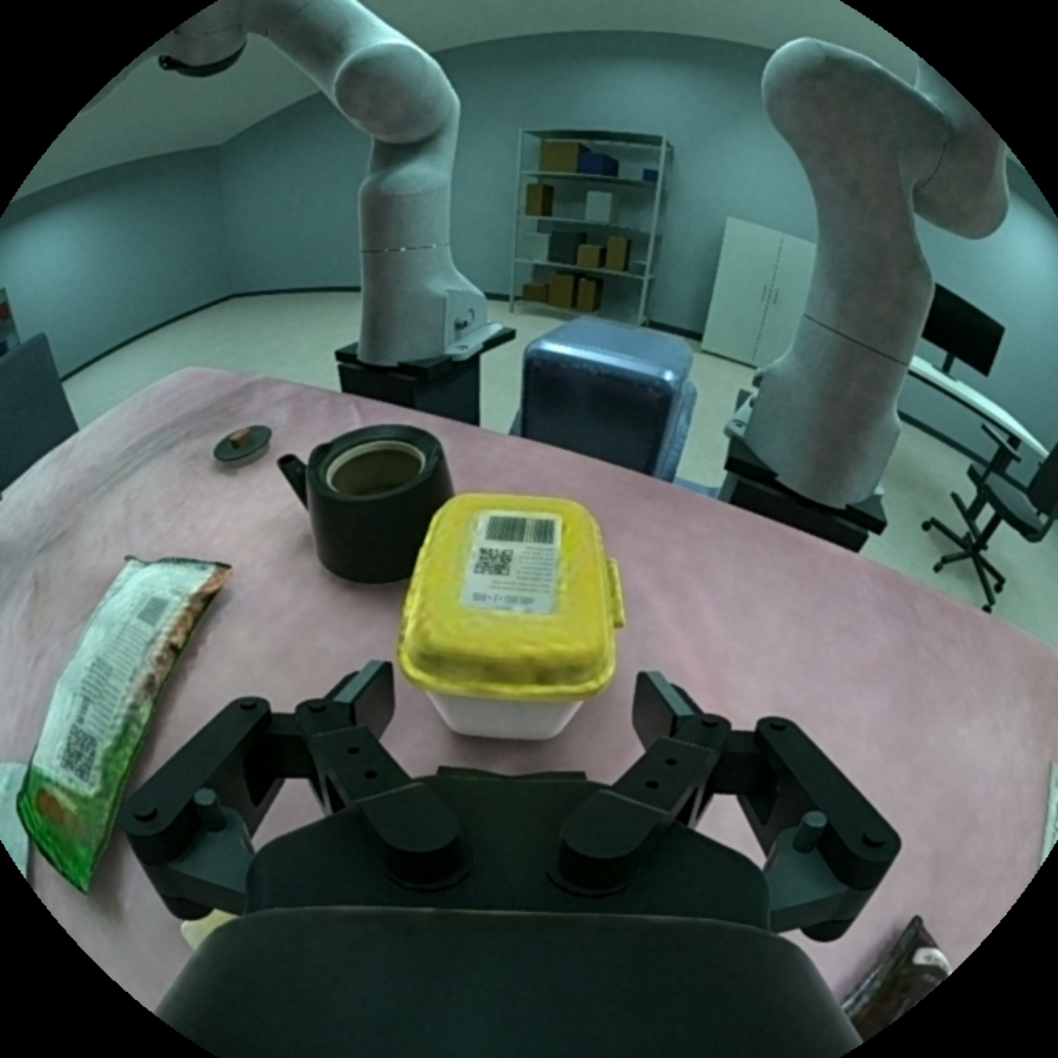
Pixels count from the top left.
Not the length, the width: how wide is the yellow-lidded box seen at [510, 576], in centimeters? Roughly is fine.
8cm
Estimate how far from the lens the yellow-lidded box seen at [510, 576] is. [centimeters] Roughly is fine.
14cm
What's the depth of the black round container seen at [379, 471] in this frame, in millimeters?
283mm
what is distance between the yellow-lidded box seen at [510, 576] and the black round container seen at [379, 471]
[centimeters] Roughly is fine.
18cm
